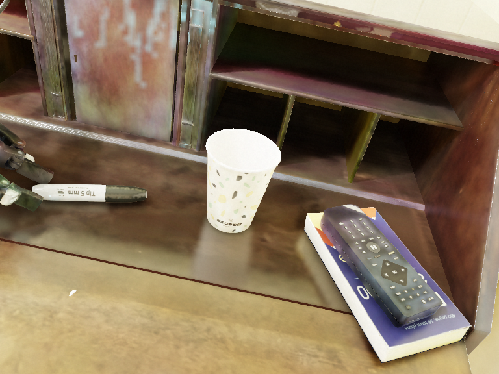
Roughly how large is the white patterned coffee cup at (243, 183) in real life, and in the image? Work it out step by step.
True size ~ 12.9 cm
Edge pixels: (243, 129), (243, 230)
Apparent size = 230 - 129 = 101 px
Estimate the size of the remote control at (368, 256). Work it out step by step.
True size ~ 16.1 cm
Edge pixels: (326, 208), (423, 318)
Apparent size = sqrt((423 - 326)**2 + (318 - 208)**2) = 147 px
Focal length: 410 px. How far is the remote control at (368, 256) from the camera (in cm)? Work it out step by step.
Depth = focal length * true size / apparent size = 410 * 16.1 / 147 = 44.9 cm
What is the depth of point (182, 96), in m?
0.61
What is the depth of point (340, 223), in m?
0.49
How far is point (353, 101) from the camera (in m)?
0.57
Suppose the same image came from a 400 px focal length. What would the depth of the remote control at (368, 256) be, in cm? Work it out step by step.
Depth = focal length * true size / apparent size = 400 * 16.1 / 147 = 43.8 cm
